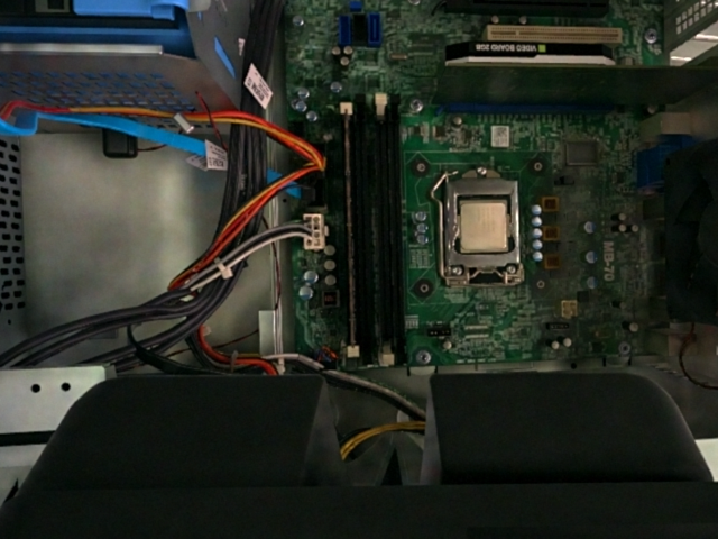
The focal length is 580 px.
Operator: How far would my fingertips travel in a straight line to get to the installed ram module seen at (351, 297)? Measure in inches.
Robot: Distance from the claw tips to the installed ram module seen at (351, 297) is estimated at 6.8 in.
Operator: State whether the blue data cable seen at (220, 161) appears left or right of the gripper.
Robot: The side of the gripper that the blue data cable seen at (220, 161) is on is the left.
Operator: L/R offset to the cpu chip seen at (484, 216) from the tips? Measure in inches.
Robot: The off-center distance of the cpu chip seen at (484, 216) from the gripper centerline is 2.0 in to the right.
Operator: Looking at the gripper, is the point at (576, 136) off to its left or its right?
Robot: Measured against the claw, the point at (576, 136) lies right.
Operator: Looking at this frame, how far are the fingertips from the point at (569, 336)? Measure in inches.
Robot: The point at (569, 336) is located 9.5 in from the end effector's fingertips.
Operator: Question for the scene: gripper goes 4 in ahead in its facing direction — is the blue data cable seen at (220, 161) still beyond it? Return a boolean.
Robot: True
Operator: Question for the scene: gripper goes 19 in ahead in its facing direction — is the cpu chip seen at (484, 216) still beyond it? Return a boolean.
Robot: False
Operator: From fingertips to the point at (343, 96), what's the distance? Measure in inches.
Robot: The distance separating the point at (343, 96) from the fingertips is 10.0 in.
